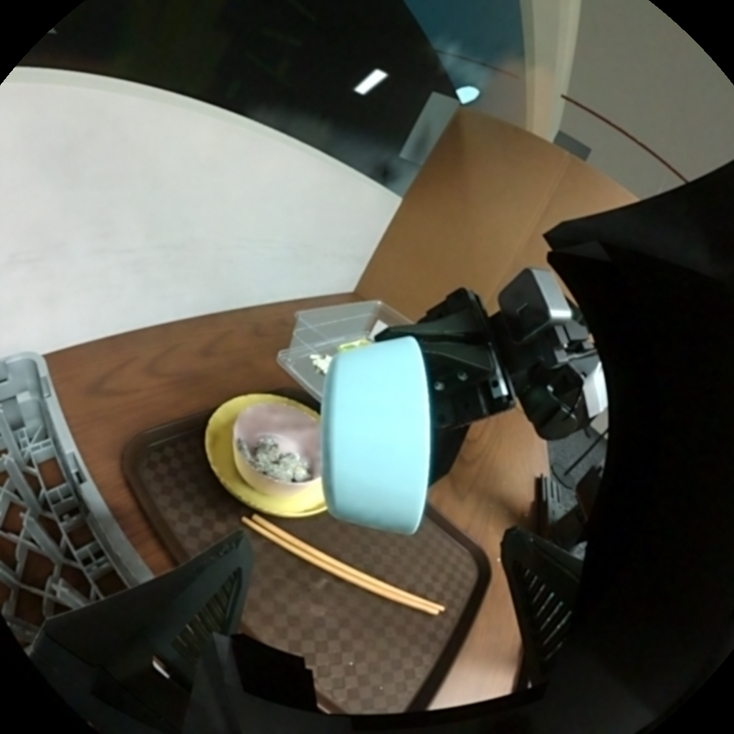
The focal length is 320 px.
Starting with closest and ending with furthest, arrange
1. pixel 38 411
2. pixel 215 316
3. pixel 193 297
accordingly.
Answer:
pixel 38 411
pixel 193 297
pixel 215 316

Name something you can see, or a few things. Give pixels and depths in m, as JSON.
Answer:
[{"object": "light blue bowl", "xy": [386, 444], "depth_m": 0.134}, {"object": "grey dishwasher rack", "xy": [28, 371], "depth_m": 0.181}]

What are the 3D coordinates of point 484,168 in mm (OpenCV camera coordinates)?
(361, -608, 798)

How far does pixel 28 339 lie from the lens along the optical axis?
9.82 inches

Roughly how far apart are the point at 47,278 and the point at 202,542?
0.37m

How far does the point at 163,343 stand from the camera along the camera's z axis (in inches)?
17.25

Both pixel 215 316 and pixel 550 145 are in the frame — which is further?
pixel 550 145

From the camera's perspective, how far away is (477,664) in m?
0.23

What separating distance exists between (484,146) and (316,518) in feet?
3.46

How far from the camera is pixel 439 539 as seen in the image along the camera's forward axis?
378mm

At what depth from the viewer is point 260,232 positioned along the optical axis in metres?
0.55

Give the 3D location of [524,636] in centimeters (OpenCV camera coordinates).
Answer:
(5.0, 8.7, 6.7)

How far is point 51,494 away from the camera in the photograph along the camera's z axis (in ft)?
0.57

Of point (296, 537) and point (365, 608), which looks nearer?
point (365, 608)

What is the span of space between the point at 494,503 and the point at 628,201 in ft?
2.97

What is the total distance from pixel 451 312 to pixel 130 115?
42.3 cm

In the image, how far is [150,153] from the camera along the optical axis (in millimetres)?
273

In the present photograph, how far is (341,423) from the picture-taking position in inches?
5.51
